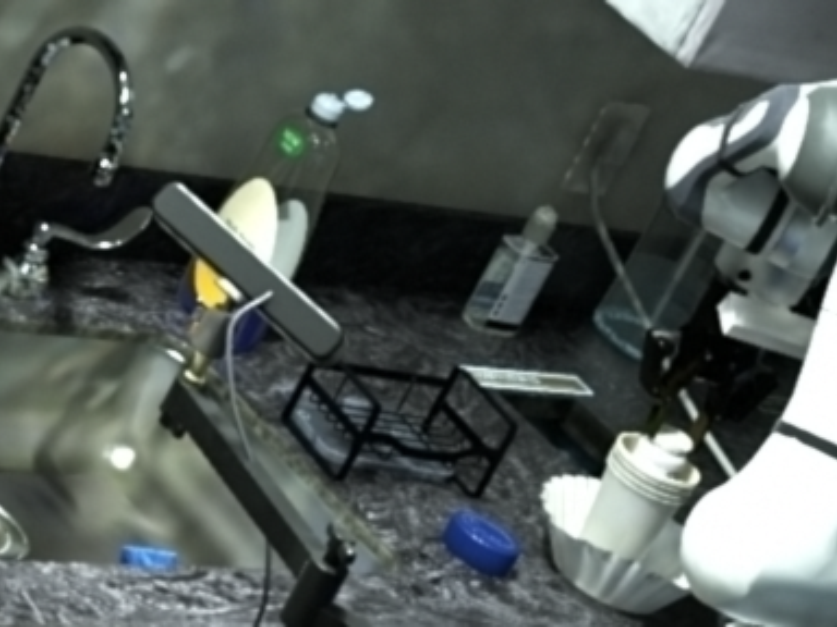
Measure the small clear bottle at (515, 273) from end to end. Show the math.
Real span ≈ 15.5 cm
Edges: (483, 332), (553, 207)
Span in the image = √((553 - 483)² + (332 - 207)²) = 143 px
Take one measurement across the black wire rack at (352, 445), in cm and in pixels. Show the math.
Real span ≈ 22.3 cm
Edges: (283, 409), (514, 438)
Span in the image = √((514 - 283)² + (438 - 409)²) = 233 px
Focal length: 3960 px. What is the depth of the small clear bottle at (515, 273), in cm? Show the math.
Depth = focal length × real span / span in the image = 3960 × 15.5 / 143 = 429.2 cm
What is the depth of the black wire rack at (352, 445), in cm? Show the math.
Depth = focal length × real span / span in the image = 3960 × 22.3 / 233 = 379.0 cm
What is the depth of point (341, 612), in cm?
267.6
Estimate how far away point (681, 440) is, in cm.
373.1
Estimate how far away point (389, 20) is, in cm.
398.0
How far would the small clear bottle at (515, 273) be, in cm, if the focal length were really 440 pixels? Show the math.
Depth = focal length × real span / span in the image = 440 × 15.5 / 143 = 47.7 cm
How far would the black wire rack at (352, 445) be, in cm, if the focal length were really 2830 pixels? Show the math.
Depth = focal length × real span / span in the image = 2830 × 22.3 / 233 = 270.9 cm
